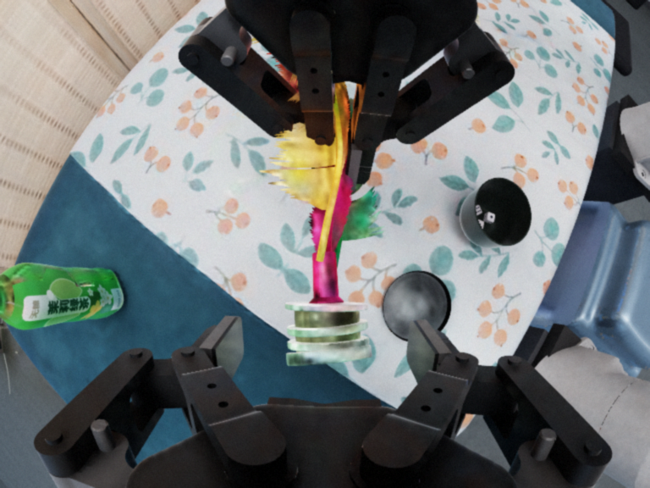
### how far in front of the tool tip is the green drink bottle at <23, 304>, along the approach
(1) 4.1cm (2) 6.3cm
1

### With respect to the gripper, is the green drink bottle at <23, 304> located on the left or on the right?
(1) right (2) left
2

### How far should the end effector advance along its axis to be level with the colourful feather toy at <332, 222>?
1.1cm.

### How far sideways must you move the gripper to be aligned with the black round container at <513, 221>?
(1) 22.9cm to the right (2) 22.9cm to the left
1

### What's the forward offset of the black round container at <513, 221> from the fingertips along the tool axis?
(1) 20.9cm (2) 44.1cm (3) 93.1cm
1

### how far ahead along the gripper direction is the spot at <269, 304>
(1) 36.2cm (2) 21.6cm
2

### How far left/right must the TCP travel to sit in line with the colourful feather toy at <332, 222>?
0.3cm to the right.

### Ignoring left-right and up-down, how far ahead of the fingers along the tool axis is the spot at <184, 432>?
(1) 30.2cm (2) 9.5cm (3) 5.4cm (4) 17.0cm
4

